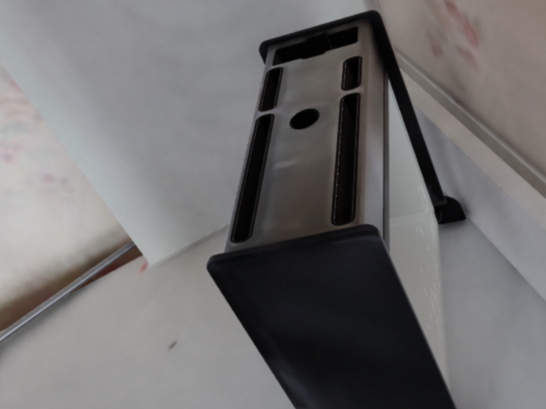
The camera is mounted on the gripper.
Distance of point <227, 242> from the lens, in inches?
14.2 inches

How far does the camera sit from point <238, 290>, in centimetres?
36.4 centimetres

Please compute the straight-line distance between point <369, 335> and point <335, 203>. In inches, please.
3.1 inches

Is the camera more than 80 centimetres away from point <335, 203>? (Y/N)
N

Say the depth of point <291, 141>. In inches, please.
15.8 inches

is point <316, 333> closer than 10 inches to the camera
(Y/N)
N

